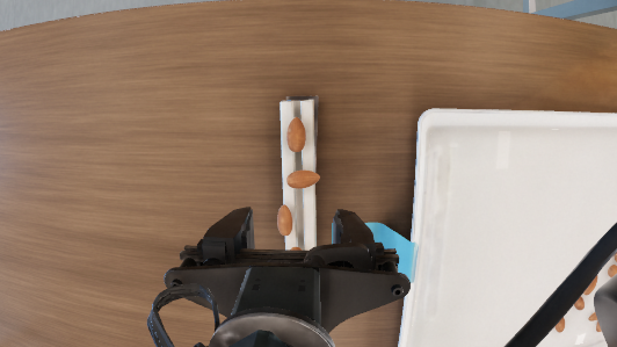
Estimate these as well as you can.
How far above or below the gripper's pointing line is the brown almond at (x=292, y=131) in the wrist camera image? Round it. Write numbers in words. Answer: up: five centimetres
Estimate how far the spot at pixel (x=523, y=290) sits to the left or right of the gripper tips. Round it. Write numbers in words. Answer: right: eighteen centimetres
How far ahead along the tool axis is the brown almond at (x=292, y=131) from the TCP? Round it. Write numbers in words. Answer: two centimetres
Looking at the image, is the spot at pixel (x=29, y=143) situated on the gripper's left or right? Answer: left
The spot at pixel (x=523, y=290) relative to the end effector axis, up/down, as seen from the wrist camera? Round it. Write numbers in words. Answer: down: nine centimetres
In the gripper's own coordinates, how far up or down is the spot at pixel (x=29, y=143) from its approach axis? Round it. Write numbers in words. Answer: up: four centimetres
